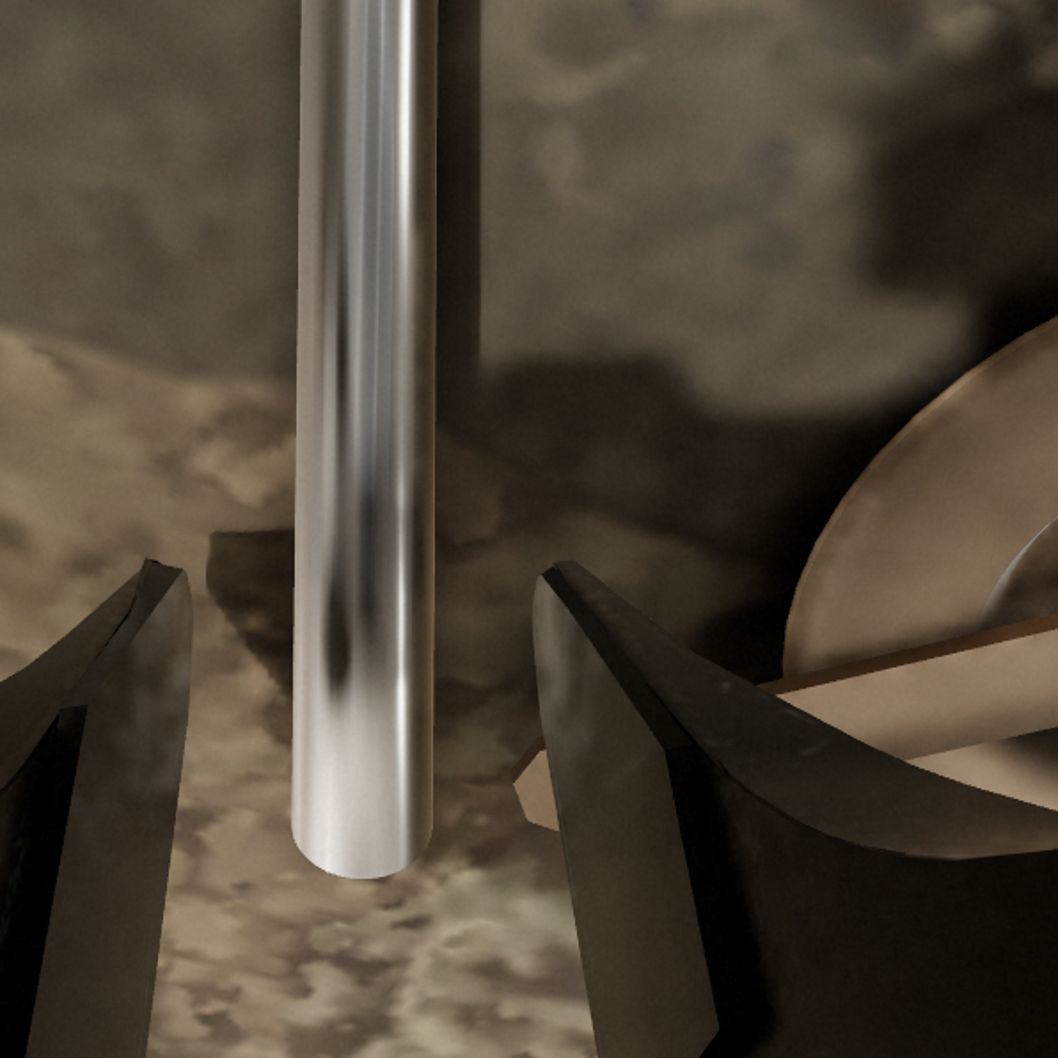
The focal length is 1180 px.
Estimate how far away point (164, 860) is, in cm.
13.1
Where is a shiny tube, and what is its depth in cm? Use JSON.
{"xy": [382, 155], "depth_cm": 11.6}
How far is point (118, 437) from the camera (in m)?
0.15
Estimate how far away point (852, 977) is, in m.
0.06
